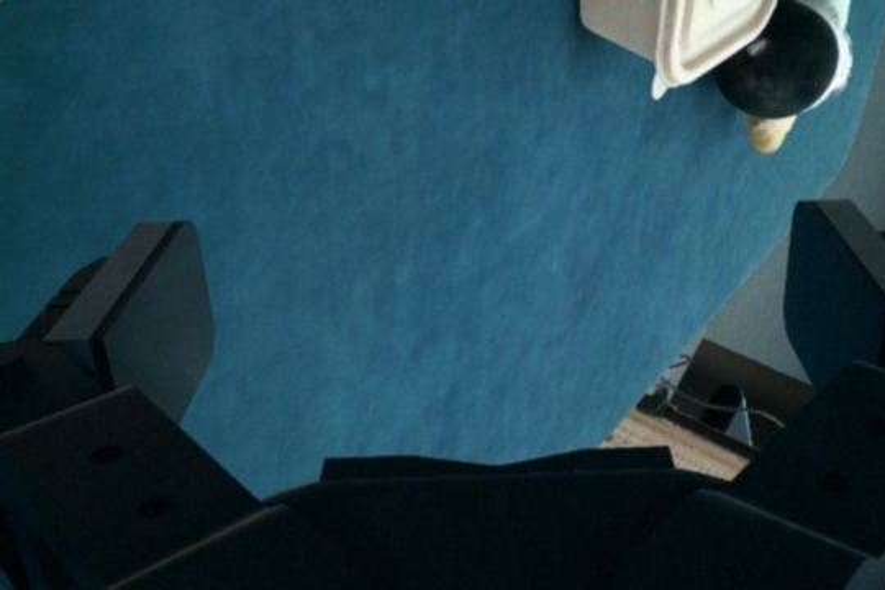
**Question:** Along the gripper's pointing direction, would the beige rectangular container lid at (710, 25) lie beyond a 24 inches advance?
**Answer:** no

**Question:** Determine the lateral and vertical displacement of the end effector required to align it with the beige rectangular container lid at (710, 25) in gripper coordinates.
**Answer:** right: 4.1 inches, down: 1.6 inches

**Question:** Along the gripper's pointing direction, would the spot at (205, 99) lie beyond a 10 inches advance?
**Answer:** no

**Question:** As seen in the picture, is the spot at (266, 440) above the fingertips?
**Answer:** no

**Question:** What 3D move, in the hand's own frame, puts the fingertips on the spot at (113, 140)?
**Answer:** left: 4.4 inches, down: 1.2 inches, forward: 5.9 inches

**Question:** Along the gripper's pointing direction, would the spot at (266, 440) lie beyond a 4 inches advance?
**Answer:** yes

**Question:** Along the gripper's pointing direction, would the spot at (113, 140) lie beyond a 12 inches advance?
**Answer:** no

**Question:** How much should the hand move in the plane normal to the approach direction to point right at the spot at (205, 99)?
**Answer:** left: 3.6 inches, down: 1.0 inches

